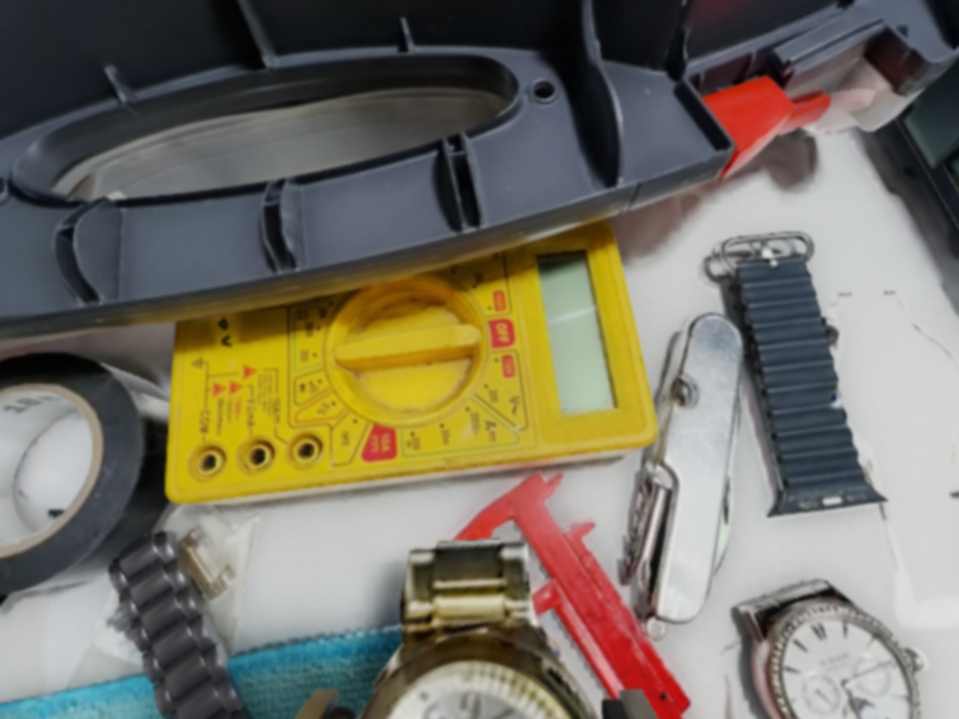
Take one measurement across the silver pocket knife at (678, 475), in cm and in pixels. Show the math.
True size: about 2.4 cm
Opposite edges: (644, 467), (731, 487)
Apparent size = sqrt((731 - 644)^2 + (487 - 467)^2) = 89 px
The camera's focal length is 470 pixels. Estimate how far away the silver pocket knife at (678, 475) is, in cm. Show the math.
Depth = focal length * true size / apparent size = 470 * 2.4 / 89 = 12.7 cm
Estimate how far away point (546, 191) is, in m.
0.111
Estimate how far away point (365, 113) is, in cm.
13.5
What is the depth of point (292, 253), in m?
0.096
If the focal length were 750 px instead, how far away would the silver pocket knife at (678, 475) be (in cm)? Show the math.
Depth = focal length * true size / apparent size = 750 * 2.4 / 89 = 20.2 cm
